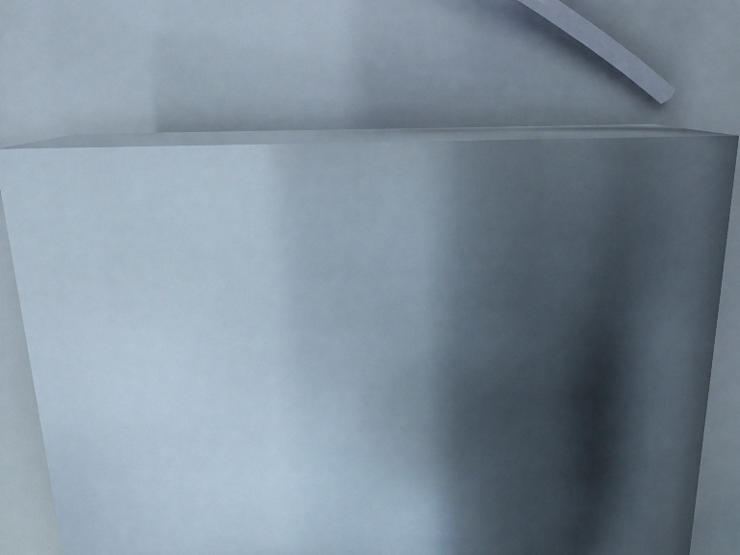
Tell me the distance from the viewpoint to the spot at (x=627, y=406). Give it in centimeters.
Maybe 7.2 cm.
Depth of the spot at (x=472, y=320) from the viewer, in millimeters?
Depth: 69 mm.
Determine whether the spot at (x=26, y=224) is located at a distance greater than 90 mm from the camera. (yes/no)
no
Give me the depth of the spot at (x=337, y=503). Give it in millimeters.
Roughly 75 mm from the viewpoint.
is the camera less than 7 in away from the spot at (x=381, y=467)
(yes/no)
yes
